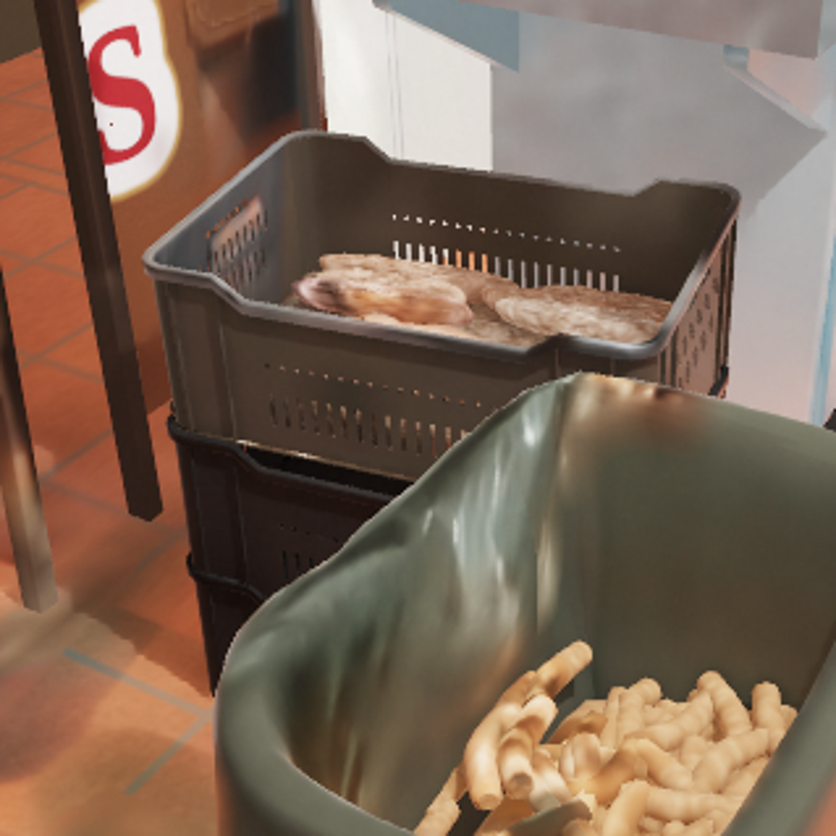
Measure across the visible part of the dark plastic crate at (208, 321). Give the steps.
Real size ≈ 66.9 cm
Opposite edges: (152, 278), (728, 353)
Size in the image = √((728 − 152)² + (353 − 278)²) = 581 px
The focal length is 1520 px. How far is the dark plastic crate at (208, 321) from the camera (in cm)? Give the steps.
Distance = focal length × real size ÷ size in the image = 1520 × 66.9 ÷ 581 = 175.0 cm
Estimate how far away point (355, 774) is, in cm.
116.4
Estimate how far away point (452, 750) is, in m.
1.302
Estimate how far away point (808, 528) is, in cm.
130.9
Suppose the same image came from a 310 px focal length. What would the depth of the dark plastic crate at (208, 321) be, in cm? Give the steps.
Distance = focal length × real size ÷ size in the image = 310 × 66.9 ÷ 581 = 35.7 cm
